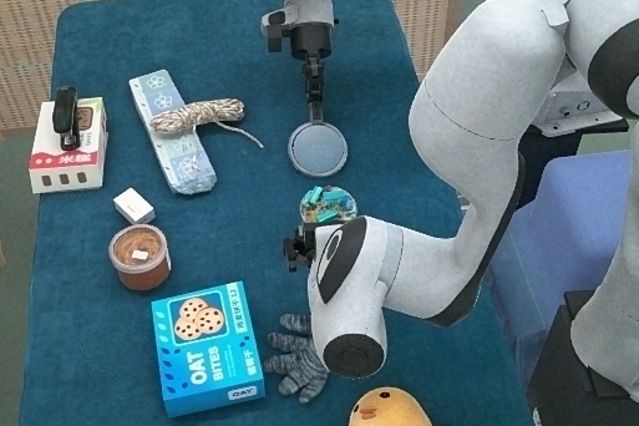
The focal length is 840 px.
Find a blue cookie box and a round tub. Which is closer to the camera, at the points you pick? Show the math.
Blue cookie box: pixel (206, 361), depth: about 117.7 cm
Round tub: pixel (160, 273), depth: about 130.9 cm
Depths: 117.7 < 130.9
Closer: blue cookie box
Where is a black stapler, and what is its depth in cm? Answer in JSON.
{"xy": [70, 137], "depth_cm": 146.2}
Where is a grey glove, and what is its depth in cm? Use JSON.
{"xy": [300, 363], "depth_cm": 121.7}
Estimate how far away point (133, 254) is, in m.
1.294
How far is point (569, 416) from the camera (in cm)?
126.2
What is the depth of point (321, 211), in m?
1.349
